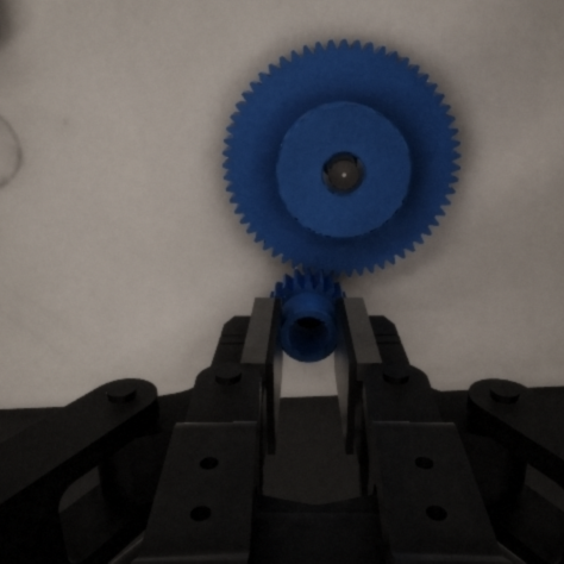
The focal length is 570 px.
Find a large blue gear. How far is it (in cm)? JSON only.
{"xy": [396, 114], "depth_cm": 14.6}
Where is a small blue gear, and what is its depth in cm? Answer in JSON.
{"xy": [300, 304], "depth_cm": 14.5}
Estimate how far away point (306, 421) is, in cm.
19.9
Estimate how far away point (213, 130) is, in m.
0.16
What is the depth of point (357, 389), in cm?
11.2
